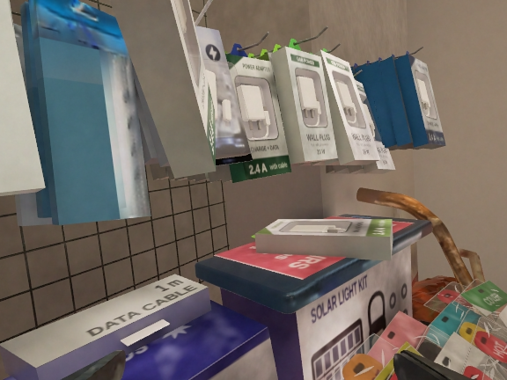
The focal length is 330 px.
How far must you still advance to be level with the charger box at (334, 231) (cm)?
29.3 centimetres.
gripper-frame offset to the surface at (47, 45) (cm)?
Left: 16.9 centimetres, up: 17.1 centimetres and forward: 17.0 centimetres.
In a straight line, how far is the surface at (147, 369) from the fingertips (cm)?
21.6 centimetres.
